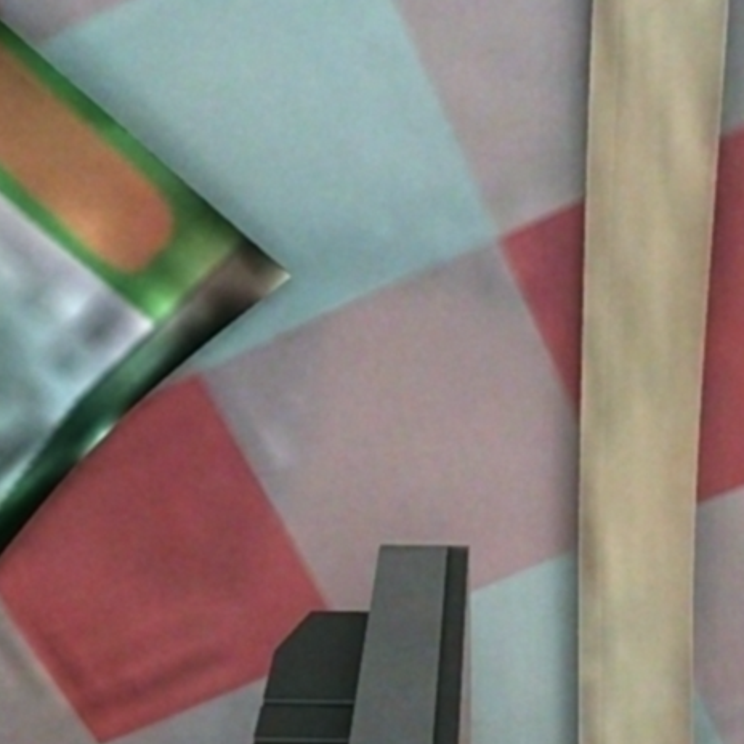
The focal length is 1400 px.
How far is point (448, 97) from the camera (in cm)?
15.8
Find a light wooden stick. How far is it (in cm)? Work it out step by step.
Pixel: (655, 491)
Endpoints: (580, 480), (695, 486)
Size in pixels = √((695 - 580)² + (486 - 480)²) = 115 px
True size ≈ 1.4 cm
Depth = focal length · true size / size in pixels = 1400 · 1.4 / 115 = 17.0 cm
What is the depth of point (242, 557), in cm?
18.4
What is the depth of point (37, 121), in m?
0.15
